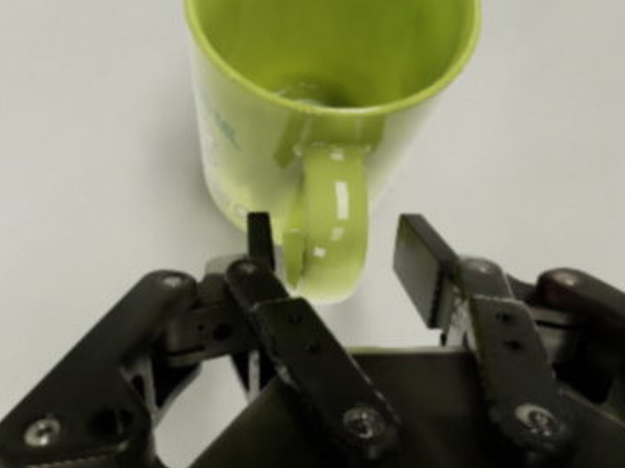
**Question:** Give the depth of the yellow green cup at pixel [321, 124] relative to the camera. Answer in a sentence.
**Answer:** I'd estimate 131 mm.

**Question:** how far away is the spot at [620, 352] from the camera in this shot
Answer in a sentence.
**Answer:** I'd estimate 121 mm.

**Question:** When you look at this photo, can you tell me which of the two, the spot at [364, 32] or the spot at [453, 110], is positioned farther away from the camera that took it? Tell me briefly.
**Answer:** The spot at [453, 110], by depth.

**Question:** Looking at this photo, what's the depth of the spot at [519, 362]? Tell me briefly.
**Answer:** Roughly 89 mm from the viewpoint.

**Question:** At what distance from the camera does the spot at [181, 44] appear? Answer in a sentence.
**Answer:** That's 248 mm.

